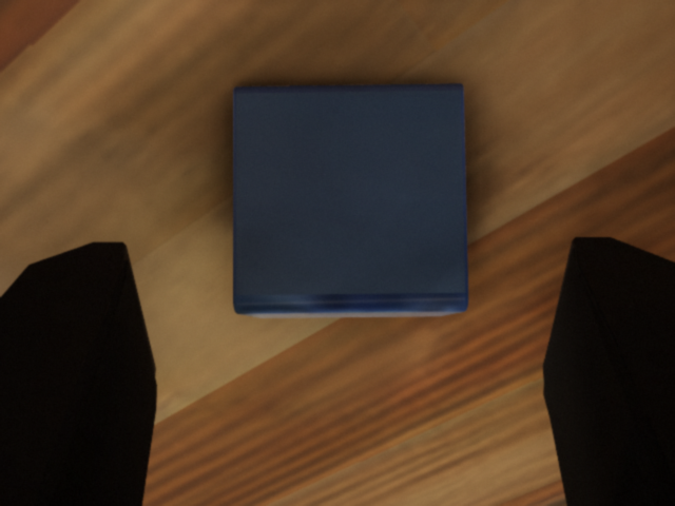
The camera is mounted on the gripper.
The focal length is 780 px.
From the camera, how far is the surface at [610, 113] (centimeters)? 10.1 centimeters
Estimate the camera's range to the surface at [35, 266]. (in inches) 3.2 inches
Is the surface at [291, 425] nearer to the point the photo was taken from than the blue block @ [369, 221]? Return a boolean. false
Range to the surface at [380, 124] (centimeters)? 9.7 centimeters
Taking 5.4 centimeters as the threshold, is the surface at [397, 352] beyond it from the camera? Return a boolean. true
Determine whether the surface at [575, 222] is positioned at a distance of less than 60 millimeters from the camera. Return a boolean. false
